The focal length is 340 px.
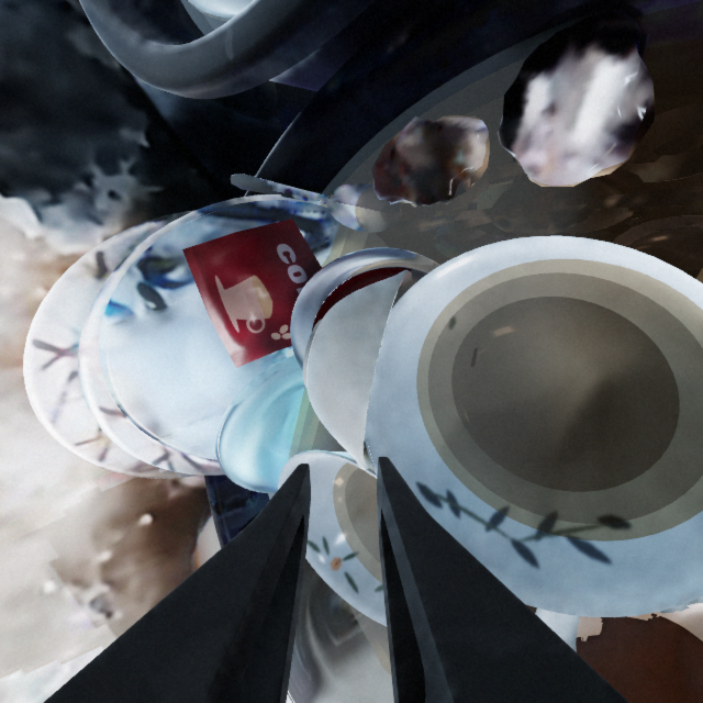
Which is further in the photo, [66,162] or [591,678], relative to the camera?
[66,162]

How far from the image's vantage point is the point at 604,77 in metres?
0.110

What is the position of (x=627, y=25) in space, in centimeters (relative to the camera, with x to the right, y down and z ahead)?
(8.7, -10.3, 10.8)

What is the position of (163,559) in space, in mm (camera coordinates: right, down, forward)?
(-186, 206, 339)

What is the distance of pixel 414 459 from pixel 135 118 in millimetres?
375

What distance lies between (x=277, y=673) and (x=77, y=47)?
1.429 feet

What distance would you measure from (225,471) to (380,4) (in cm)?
28.8

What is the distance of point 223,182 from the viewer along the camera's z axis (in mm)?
366

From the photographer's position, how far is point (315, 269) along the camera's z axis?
0.215m

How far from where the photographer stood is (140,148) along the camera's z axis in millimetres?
311

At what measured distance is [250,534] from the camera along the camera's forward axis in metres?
0.070

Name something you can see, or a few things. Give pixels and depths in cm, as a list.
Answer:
- red sachet (266,266): 20.0 cm
- spoon (344,204): 20.1 cm
- bowl (345,377): 14.1 cm

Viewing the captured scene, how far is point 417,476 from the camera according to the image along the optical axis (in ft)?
0.602

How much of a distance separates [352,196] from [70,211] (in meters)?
0.240

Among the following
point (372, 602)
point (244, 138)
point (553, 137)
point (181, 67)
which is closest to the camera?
point (553, 137)

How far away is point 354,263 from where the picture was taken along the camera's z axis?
19.2 centimetres

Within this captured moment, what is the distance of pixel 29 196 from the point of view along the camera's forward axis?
0.258 m

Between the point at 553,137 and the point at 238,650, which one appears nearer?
the point at 238,650
